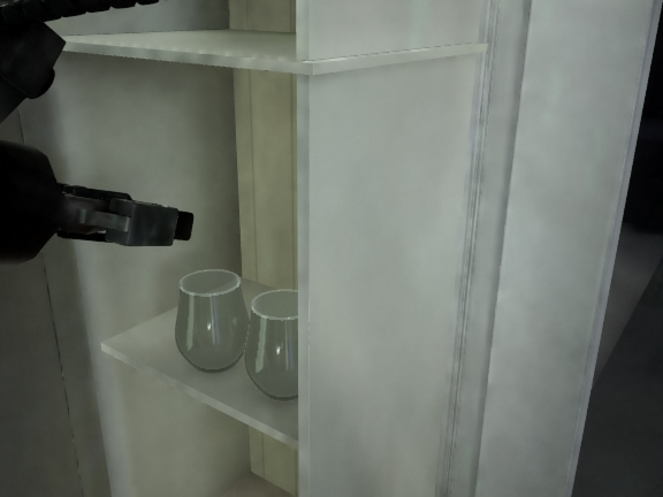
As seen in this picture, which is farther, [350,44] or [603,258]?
[603,258]

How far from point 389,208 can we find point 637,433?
43.13 inches

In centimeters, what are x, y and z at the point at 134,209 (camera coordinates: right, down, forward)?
(-12.1, -2.4, 38.9)

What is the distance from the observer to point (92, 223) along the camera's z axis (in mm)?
395

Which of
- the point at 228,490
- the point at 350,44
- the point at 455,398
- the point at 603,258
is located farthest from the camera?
the point at 228,490

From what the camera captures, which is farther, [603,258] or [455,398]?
[455,398]

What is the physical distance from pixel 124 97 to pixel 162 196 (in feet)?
0.455

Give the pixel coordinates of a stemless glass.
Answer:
(202, 312)

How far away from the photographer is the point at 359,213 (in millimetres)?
553

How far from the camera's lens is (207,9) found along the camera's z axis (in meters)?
0.821

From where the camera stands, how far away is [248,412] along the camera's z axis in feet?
2.201

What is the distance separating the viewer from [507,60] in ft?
2.236

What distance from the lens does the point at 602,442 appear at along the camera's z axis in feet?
4.438

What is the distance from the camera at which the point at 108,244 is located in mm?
779

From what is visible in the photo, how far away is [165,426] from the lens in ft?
3.061

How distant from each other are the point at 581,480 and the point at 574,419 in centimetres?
59.2

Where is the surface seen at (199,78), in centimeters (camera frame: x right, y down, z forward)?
(-17.4, -22.4, 83.6)

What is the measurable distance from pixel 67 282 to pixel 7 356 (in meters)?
0.110
